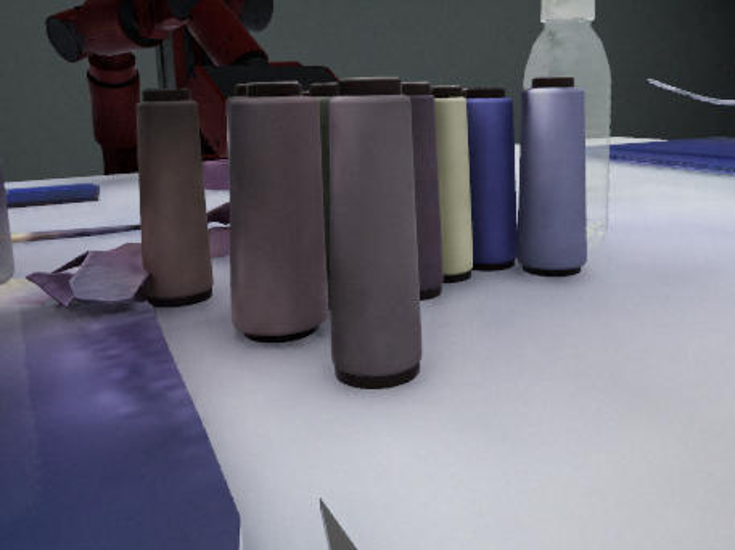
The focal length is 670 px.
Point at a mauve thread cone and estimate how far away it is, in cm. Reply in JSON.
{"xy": [272, 306], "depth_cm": 32.4}
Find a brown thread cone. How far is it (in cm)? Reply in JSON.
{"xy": [169, 158], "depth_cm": 38.0}
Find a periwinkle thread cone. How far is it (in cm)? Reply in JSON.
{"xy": [550, 161], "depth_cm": 41.9}
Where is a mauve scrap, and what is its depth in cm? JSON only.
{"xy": [129, 275], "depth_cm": 37.4}
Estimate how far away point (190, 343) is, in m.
0.336
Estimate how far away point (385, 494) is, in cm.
20.8
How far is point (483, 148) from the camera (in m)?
0.437
